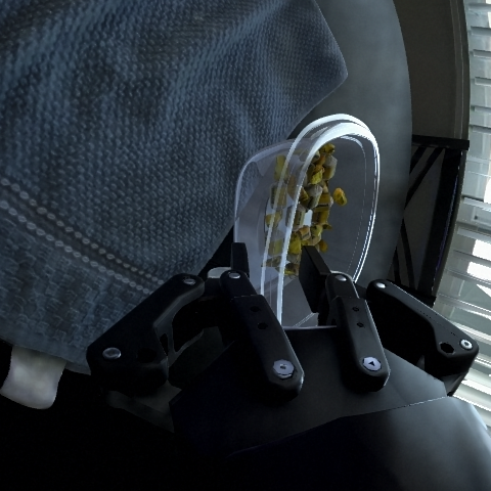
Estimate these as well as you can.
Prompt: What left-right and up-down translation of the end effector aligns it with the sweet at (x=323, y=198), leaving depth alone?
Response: 0.065 meters right / 0.010 meters up

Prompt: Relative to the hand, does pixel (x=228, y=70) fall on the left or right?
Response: left

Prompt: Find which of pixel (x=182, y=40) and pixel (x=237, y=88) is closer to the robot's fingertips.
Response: pixel (x=237, y=88)

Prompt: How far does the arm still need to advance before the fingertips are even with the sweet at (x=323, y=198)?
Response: 0.105 meters

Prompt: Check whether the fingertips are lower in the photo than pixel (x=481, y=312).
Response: no

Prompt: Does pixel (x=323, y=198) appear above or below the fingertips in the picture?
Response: above

